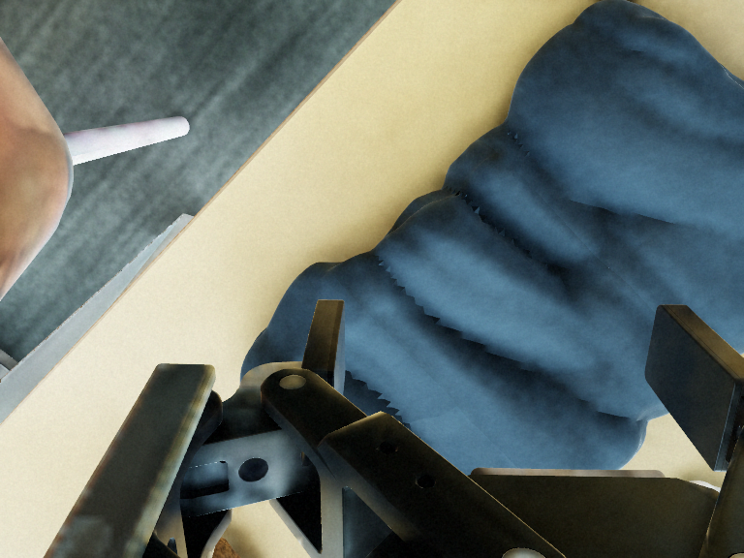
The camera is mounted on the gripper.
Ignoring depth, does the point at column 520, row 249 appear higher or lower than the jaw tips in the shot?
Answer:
Higher.
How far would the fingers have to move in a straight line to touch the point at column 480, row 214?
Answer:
0.053 m.
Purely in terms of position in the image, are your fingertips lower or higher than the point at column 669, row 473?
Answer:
Higher.
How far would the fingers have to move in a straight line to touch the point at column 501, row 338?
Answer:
0.042 m.
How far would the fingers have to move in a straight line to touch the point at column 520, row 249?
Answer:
0.050 m.
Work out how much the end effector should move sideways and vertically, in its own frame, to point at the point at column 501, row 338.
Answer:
Right: 0.010 m, down: 0.023 m.
